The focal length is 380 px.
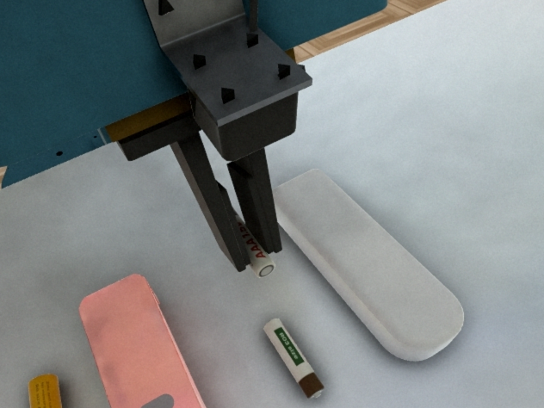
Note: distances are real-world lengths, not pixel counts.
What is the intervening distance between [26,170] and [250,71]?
29.15 inches

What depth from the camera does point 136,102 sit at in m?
0.115

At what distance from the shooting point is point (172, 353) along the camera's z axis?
0.163 metres

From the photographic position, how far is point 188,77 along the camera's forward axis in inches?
4.06

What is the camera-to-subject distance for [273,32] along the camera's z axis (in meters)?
0.128

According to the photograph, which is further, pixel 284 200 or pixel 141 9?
pixel 284 200

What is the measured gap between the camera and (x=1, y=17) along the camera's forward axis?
0.305ft

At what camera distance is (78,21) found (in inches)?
3.98

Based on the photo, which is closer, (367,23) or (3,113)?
(3,113)

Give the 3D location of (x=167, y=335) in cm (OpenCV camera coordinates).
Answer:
(-4.9, 6.2, 16.9)

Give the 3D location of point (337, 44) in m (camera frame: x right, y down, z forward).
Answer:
(0.232, -0.560, 1.499)

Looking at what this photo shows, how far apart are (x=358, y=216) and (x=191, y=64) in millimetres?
151

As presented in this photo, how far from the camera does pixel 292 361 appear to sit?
18.6 centimetres

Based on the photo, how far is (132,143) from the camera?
0.402ft

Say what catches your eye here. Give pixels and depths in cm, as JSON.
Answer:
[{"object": "white remote control", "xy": [333, 237], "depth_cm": 22.2}, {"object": "small white battery", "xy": [312, 384], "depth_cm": 17.7}]

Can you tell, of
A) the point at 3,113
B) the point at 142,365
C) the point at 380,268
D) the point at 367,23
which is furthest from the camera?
the point at 367,23

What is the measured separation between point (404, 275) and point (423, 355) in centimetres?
4.0

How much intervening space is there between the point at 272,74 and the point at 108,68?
46 millimetres
